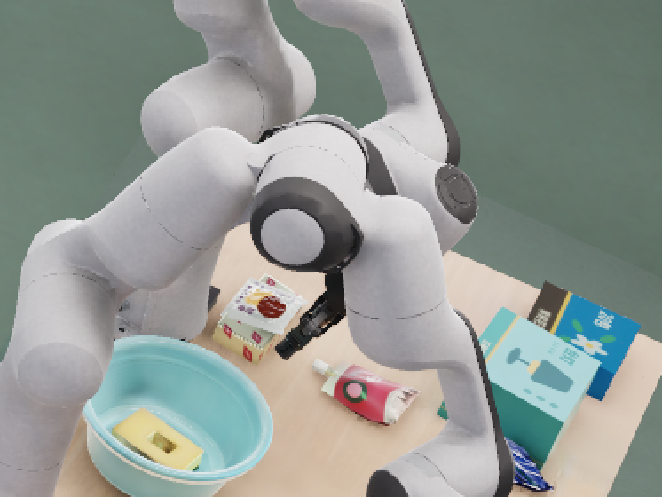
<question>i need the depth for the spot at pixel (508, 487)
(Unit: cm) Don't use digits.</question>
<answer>four hundred fourteen centimetres</answer>
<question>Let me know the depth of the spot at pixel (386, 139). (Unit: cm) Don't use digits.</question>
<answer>four hundred thirty-one centimetres</answer>
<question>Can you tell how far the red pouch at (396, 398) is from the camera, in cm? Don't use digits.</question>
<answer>four hundred sixty-nine centimetres</answer>
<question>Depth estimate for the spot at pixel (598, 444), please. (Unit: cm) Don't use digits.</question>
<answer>four hundred seventy-eight centimetres</answer>
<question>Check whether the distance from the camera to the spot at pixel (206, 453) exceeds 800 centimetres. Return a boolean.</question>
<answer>false</answer>
